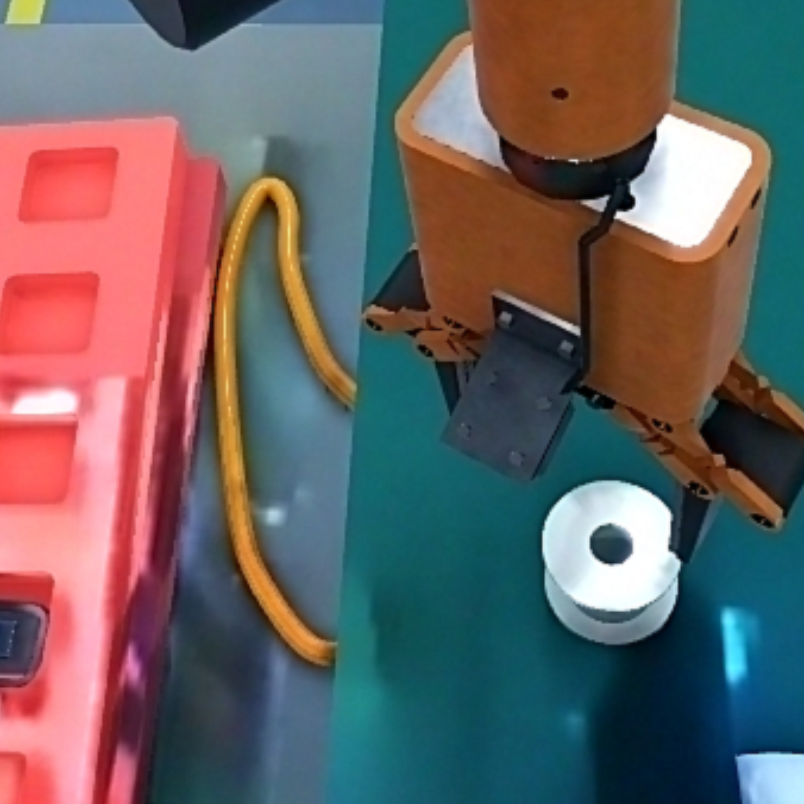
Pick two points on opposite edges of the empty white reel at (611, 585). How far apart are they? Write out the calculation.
True span ≈ 6.3 cm
Edge pixels: (611, 480), (611, 646)
Span in the image = 646 - 480 = 166 px
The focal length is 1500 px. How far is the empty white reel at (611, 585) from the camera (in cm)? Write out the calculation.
Distance from the camera = focal length × true span / span in the image = 1500 × 6.3 / 166 = 56.9 cm
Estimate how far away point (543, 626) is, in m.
0.573
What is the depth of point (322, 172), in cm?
85.2
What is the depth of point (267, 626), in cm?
71.1
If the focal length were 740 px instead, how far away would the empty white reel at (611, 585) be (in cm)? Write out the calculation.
Distance from the camera = focal length × true span / span in the image = 740 × 6.3 / 166 = 28.1 cm
